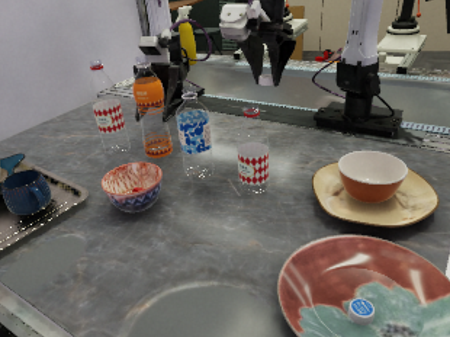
object width the clear bottle at x=247, y=137 = 5.7 cm
measured depth of the orange drink bottle at x=151, y=106 = 76.5 cm
the clear bottle at x=247, y=137 end-to-end length = 17.2 cm
